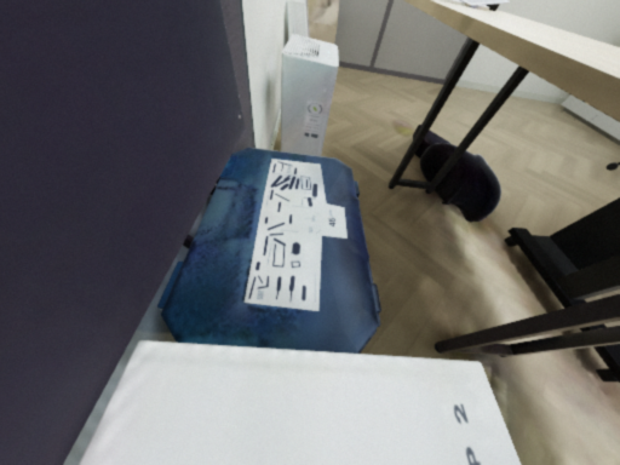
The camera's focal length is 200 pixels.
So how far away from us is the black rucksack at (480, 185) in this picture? The black rucksack at (480, 185) appears at a camera distance of 1007 millimetres.
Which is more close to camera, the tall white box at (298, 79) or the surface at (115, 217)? From the camera's viewpoint, the closer of the tall white box at (298, 79) and the surface at (115, 217) is the surface at (115, 217).
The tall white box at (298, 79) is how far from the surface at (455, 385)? Measured point to point, the surface at (455, 385) and the tall white box at (298, 79) are 988 millimetres apart.
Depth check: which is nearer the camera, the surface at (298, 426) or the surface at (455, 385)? Comparing the surface at (298, 426) and the surface at (455, 385), the smaller distance from the camera belongs to the surface at (298, 426).
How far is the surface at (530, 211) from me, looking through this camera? From where the picture was taken, the surface at (530, 211) is about 1213 millimetres away.
